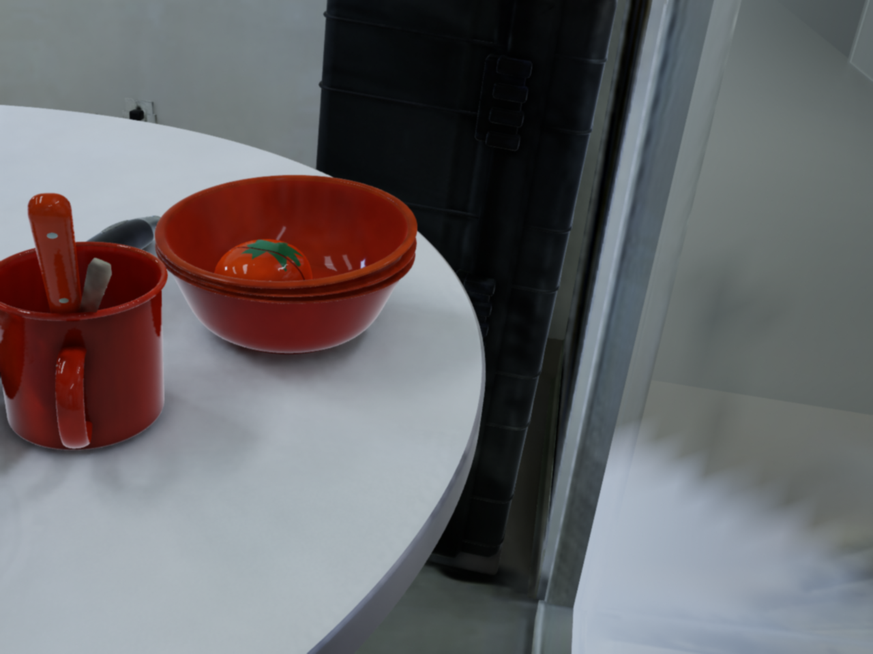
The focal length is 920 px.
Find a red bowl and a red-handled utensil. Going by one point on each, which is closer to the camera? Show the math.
Red bowl: at (329, 234), depth ≈ 64.5 cm
Red-handled utensil: at (56, 254), depth ≈ 38.7 cm
Comparison: 38.7 < 64.5
Closer to the camera: red-handled utensil
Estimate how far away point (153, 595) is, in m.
0.386
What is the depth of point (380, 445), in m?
0.496
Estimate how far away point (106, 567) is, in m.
0.397
